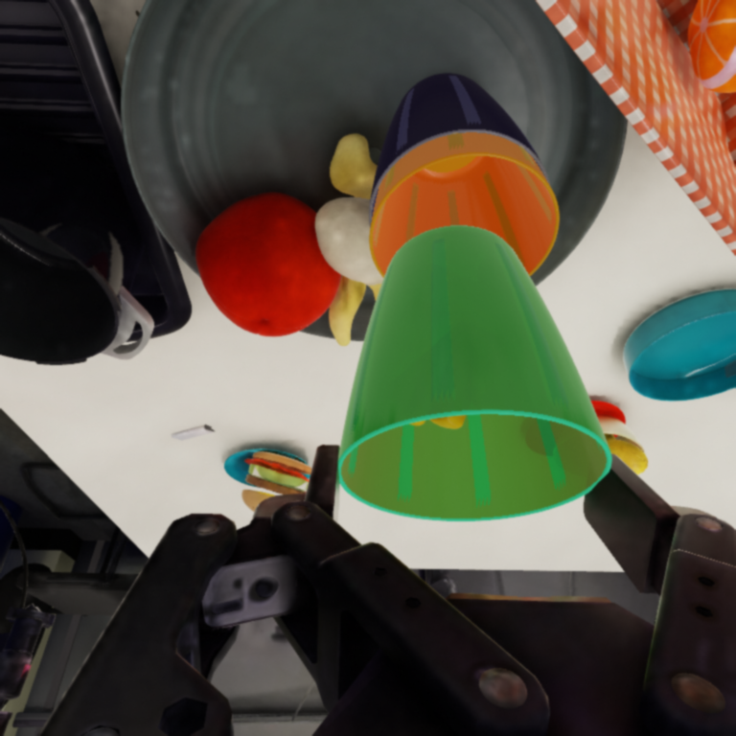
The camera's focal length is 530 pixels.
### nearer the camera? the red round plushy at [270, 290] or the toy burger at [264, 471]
The red round plushy sits closer.

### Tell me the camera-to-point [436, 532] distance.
0.781 meters from the camera.

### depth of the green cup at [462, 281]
Approximately 0.154 meters.

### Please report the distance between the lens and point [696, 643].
About 0.076 meters from the camera.

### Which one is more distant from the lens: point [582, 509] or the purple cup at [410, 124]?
Point [582, 509] sits farther back.

